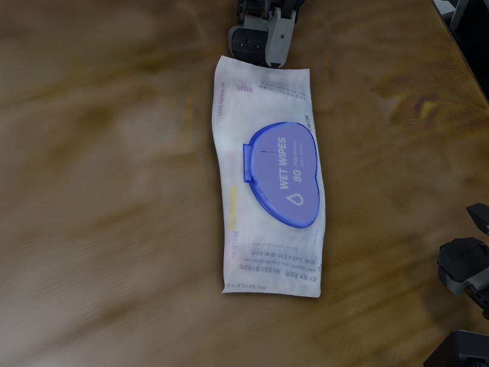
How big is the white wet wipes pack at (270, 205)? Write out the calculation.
Physical size ≈ 23.6 cm
Edge pixels: (263, 67), (275, 293)
Size in pixels = √((275 - 263)² + (293 - 67)²) = 226 px
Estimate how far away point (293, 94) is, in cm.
69.6
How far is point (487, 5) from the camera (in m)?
0.862
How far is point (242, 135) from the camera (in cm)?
65.0
